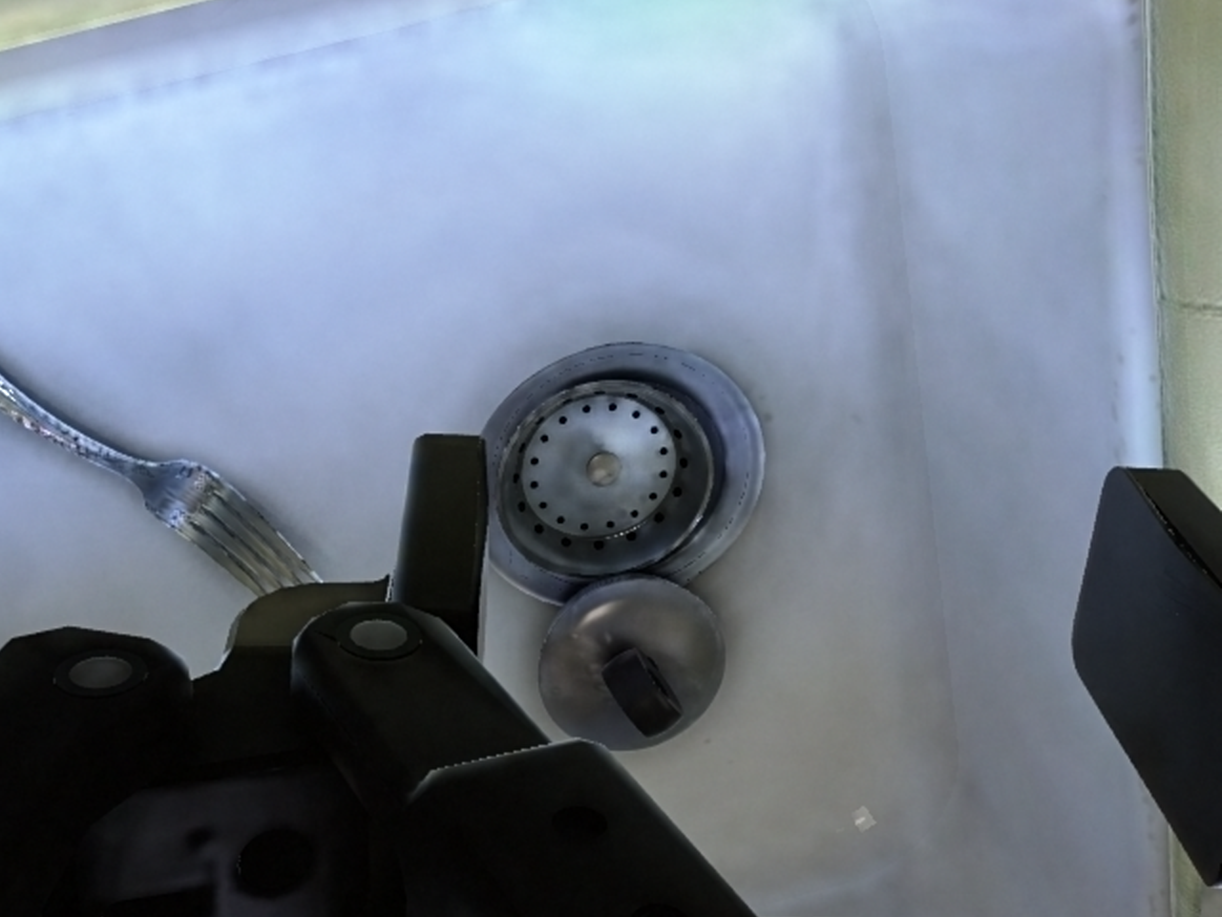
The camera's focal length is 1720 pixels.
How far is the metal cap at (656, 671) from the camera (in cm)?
70.7
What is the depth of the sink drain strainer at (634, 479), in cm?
66.1
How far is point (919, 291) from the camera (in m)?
0.604
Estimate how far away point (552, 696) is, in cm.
67.2
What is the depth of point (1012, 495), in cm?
57.7
